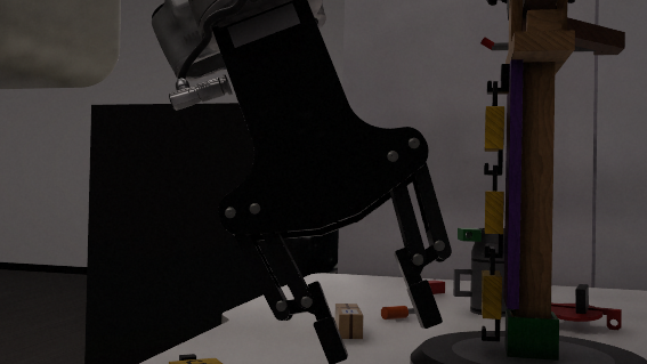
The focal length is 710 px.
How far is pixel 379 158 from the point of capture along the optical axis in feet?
0.950

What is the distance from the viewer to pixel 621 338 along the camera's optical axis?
70.7 cm

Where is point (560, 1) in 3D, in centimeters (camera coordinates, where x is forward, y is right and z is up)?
(46.5, 15.5, 11.7)

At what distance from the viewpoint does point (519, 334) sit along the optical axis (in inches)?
18.36

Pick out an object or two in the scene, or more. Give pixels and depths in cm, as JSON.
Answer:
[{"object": "post", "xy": [535, 73], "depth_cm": 47.1}, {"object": "orange pointed cylinder", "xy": [396, 310], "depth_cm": 77.4}]

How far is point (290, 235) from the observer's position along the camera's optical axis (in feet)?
1.009

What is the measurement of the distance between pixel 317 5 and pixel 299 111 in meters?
0.058

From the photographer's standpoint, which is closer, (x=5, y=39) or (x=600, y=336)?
(x=5, y=39)

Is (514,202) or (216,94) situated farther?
(514,202)

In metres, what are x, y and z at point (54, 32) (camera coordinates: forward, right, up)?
(0.589, -0.225, 0.125)

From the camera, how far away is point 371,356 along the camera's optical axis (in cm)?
60.4

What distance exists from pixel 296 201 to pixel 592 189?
927 millimetres

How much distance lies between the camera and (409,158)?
0.289 meters

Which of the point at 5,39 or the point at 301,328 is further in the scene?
the point at 301,328

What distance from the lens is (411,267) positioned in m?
0.286

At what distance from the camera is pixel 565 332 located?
729 millimetres

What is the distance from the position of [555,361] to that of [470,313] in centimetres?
37.2

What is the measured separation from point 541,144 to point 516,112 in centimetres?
2.8
